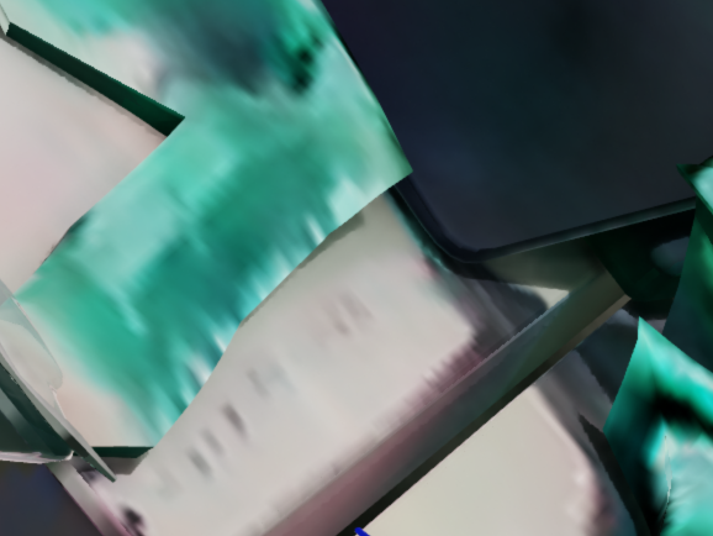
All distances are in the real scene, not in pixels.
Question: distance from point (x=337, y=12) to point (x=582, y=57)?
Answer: 6.6 centimeters

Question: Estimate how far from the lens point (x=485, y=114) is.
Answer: 67.0 centimeters

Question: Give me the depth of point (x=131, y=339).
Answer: 51.3 centimeters

